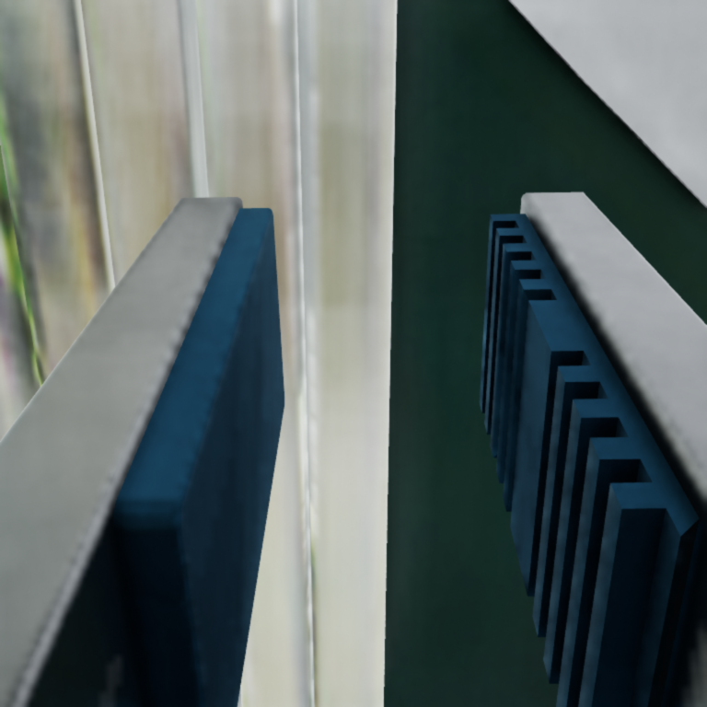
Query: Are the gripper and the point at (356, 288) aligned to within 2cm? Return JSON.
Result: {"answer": true}
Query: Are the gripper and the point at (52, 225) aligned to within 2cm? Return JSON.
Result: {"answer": false}
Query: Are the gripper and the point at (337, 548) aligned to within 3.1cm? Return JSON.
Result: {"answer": false}
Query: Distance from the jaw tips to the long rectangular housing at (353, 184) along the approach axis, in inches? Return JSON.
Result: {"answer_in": 1.0}
